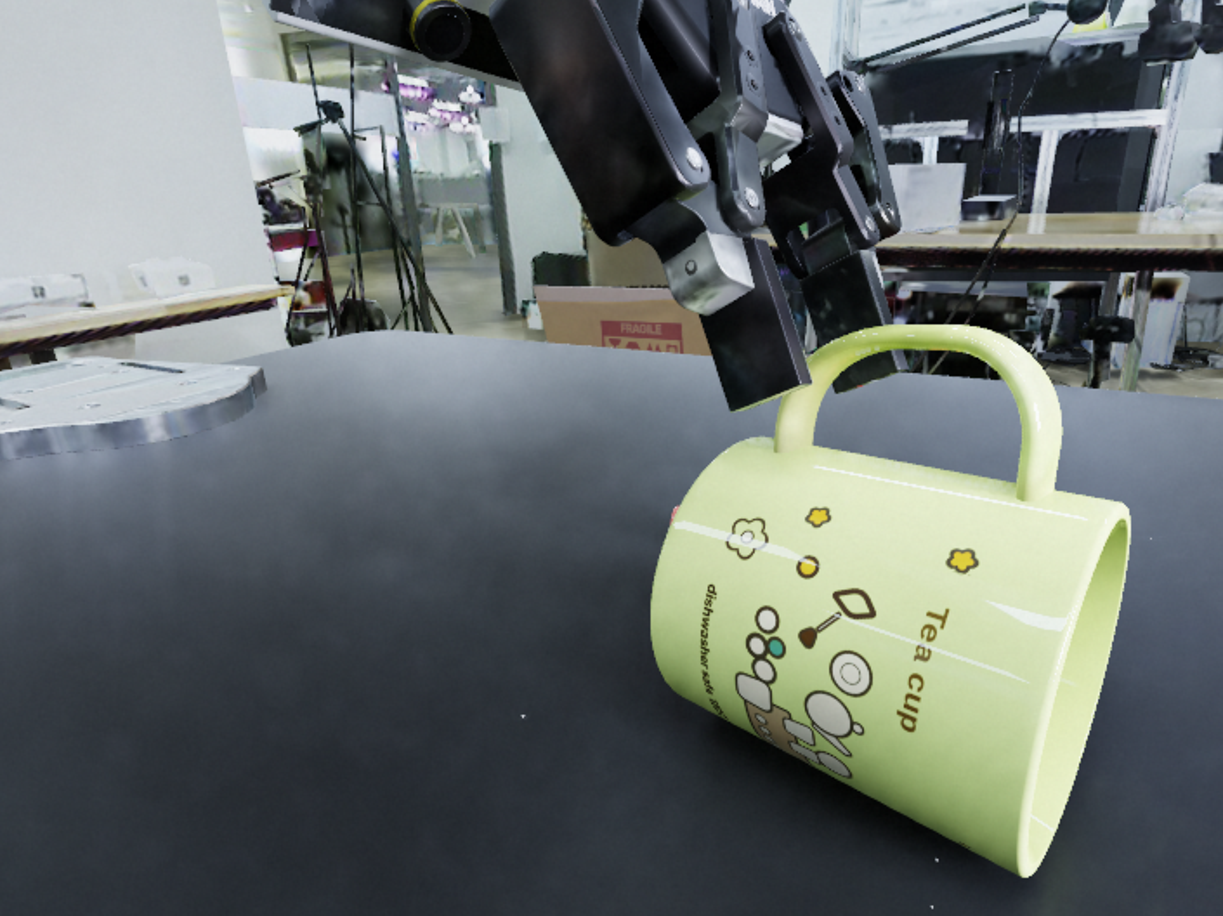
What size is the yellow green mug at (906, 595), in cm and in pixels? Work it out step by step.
True span ≈ 10.5 cm
Opposite edges: (815, 768), (1033, 358)
Span in the image = sqrt((1033 - 815)^2 + (768 - 358)^2) = 464 px
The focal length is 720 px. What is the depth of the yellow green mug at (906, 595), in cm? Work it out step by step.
Distance = focal length * true span / span in the image = 720 * 10.5 / 464 = 16.3 cm
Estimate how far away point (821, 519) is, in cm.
17.0
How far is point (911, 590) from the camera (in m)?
0.150
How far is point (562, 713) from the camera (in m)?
0.224
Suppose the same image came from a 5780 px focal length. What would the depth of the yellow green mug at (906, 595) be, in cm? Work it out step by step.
Distance = focal length * true span / span in the image = 5780 * 10.5 / 464 = 130.8 cm
